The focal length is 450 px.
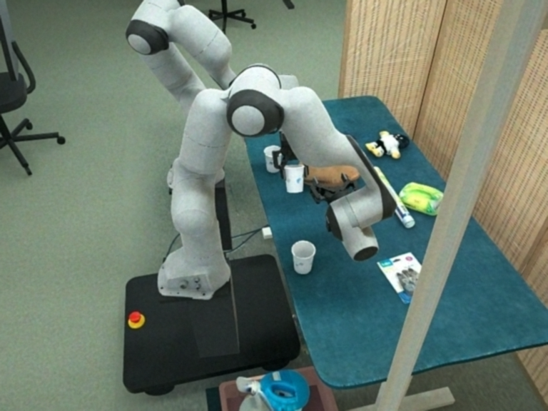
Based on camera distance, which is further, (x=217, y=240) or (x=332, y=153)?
(x=217, y=240)

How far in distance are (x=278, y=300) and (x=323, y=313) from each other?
0.729 metres

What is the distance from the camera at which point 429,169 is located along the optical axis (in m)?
1.793

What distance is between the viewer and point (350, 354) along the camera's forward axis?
120.7 centimetres

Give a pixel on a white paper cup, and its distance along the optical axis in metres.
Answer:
(290,171), 1.499 metres

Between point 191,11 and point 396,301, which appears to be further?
point 396,301

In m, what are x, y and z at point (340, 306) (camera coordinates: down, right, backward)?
(0.297, 0.194, -1.320)

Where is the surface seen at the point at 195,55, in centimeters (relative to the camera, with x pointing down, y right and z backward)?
(-42.2, -22.1, -125.9)

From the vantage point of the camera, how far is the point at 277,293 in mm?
2041

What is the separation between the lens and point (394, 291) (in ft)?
4.451

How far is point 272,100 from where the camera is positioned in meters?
0.922

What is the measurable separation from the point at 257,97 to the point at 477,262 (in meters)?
0.953

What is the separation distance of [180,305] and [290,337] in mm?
516

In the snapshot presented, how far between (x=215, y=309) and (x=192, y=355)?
1.689 feet

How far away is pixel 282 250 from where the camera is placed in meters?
1.487

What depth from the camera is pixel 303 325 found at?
1.274 m

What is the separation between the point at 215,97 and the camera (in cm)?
98.3

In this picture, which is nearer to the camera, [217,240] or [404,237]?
[217,240]
